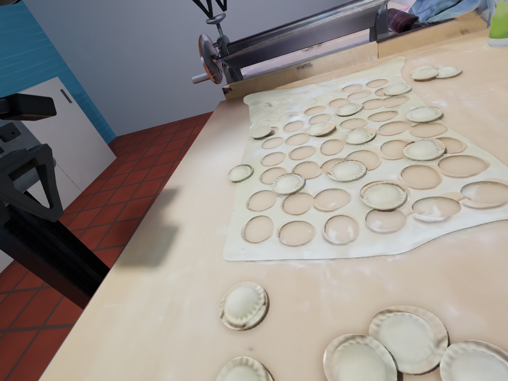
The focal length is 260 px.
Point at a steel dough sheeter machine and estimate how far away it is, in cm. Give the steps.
Pixel: (304, 32)
Edges: (215, 62), (387, 12)
Span in the image = sqrt((387 - 215)**2 + (62 - 12)**2) = 179 px
Actual span ~ 50.3 cm
Distance = focal length * actual span / span in the image = 260 * 50.3 / 179 = 73.1 cm
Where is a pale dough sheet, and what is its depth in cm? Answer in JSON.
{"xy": [297, 101], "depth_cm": 62.8}
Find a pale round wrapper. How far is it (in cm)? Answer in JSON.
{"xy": [395, 198], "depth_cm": 29.7}
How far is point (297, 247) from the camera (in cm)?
29.4
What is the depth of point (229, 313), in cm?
25.2
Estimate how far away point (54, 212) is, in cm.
28.3
